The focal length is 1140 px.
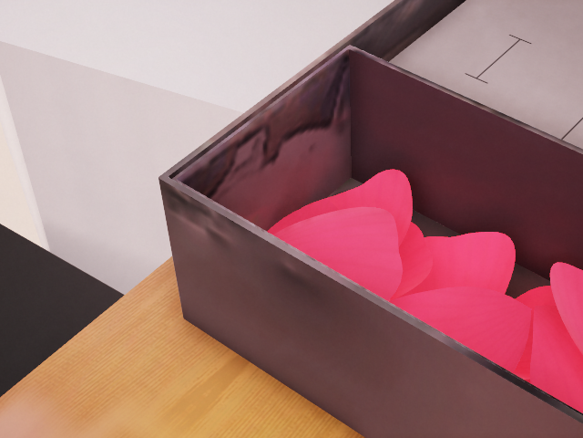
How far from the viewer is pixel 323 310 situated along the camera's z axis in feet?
0.784

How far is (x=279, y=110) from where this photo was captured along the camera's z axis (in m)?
0.276

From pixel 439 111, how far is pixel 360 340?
70mm

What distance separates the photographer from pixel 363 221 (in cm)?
27.7

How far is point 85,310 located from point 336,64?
27.69 inches

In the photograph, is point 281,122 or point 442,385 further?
point 281,122

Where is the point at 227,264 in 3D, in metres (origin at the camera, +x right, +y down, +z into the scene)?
(-0.014, 0.010, 0.256)

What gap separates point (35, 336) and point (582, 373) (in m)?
0.750

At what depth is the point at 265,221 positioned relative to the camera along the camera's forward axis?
29.3 centimetres

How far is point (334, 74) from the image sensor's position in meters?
0.288

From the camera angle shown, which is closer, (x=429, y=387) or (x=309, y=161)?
(x=429, y=387)

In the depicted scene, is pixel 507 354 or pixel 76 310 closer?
pixel 507 354

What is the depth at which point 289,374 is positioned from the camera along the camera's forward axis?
266 millimetres

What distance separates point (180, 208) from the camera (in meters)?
0.255

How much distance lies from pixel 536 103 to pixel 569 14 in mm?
42

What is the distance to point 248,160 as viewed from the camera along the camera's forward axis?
0.902ft

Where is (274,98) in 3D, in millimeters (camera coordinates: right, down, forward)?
(-4, -29, 274)
